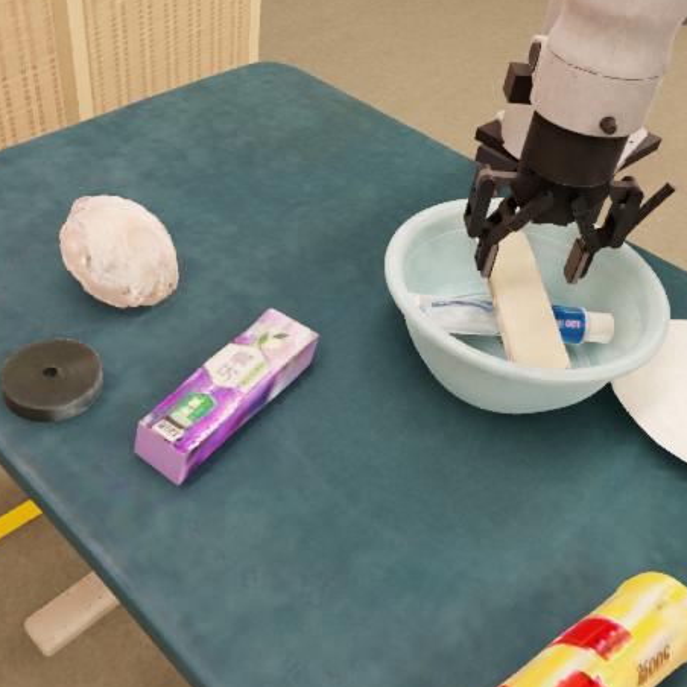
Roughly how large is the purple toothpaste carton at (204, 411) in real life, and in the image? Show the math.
Real span ≈ 18.8 cm
Endpoints: (149, 462), (300, 324)
Span in pixels = √((300 − 149)² + (462 − 324)²) = 205 px
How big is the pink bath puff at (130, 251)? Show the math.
Real span ≈ 11.2 cm
Endpoints: (60, 251), (175, 251)
Span in pixels = 175 − 60 = 115 px
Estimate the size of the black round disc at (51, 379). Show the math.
Real span ≈ 8.6 cm
Endpoints: (0, 388), (101, 371)
Span in pixels = √((101 − 0)² + (388 − 371)²) = 102 px
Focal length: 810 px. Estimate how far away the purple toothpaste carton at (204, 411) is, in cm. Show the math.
Distance from the camera = focal length × real span ÷ span in pixels = 810 × 18.8 ÷ 205 = 74.3 cm
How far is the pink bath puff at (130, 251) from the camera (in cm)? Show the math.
Distance from the camera = focal length × real span ÷ span in pixels = 810 × 11.2 ÷ 115 = 78.9 cm
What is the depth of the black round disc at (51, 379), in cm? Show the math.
Distance from the camera = focal length × real span ÷ span in pixels = 810 × 8.6 ÷ 102 = 68.3 cm
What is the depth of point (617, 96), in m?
0.573
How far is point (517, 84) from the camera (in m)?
0.670
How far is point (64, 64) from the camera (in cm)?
147.6
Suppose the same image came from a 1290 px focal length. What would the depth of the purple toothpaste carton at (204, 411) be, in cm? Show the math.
Distance from the camera = focal length × real span ÷ span in pixels = 1290 × 18.8 ÷ 205 = 118.3 cm
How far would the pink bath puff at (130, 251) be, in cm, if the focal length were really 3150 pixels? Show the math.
Distance from the camera = focal length × real span ÷ span in pixels = 3150 × 11.2 ÷ 115 = 306.8 cm
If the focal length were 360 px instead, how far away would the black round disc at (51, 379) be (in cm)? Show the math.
Distance from the camera = focal length × real span ÷ span in pixels = 360 × 8.6 ÷ 102 = 30.4 cm
